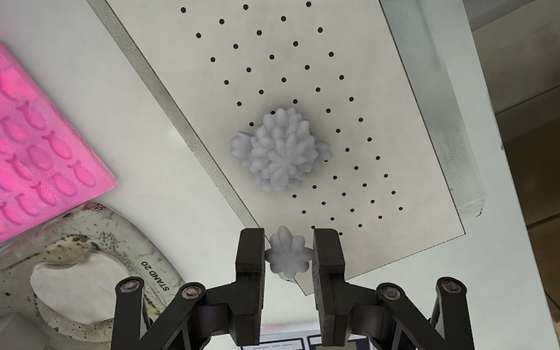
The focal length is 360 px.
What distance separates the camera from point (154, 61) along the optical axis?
0.464 feet

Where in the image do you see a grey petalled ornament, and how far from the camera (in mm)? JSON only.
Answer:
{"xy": [288, 247], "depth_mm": 115}

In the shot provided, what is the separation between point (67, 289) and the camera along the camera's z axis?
0.361 metres

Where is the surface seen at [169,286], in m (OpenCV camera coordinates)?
(-0.113, 0.115, 0.371)

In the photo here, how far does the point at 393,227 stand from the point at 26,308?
1.323 ft

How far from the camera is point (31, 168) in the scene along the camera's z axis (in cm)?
31.9

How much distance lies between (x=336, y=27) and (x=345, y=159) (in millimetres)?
55

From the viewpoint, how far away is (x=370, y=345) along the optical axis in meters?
0.411

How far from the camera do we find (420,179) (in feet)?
0.542

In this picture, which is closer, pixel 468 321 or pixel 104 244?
pixel 468 321

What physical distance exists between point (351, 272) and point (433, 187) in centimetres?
6.1

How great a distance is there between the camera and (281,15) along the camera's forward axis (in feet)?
0.440

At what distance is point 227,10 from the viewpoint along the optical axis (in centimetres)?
13.3

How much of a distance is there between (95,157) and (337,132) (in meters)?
0.250

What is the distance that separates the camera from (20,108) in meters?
0.294

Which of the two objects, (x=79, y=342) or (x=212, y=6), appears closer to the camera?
(x=212, y=6)

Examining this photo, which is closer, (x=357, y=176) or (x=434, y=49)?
(x=357, y=176)

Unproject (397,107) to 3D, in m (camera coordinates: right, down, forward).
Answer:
(0.049, -0.028, 0.150)
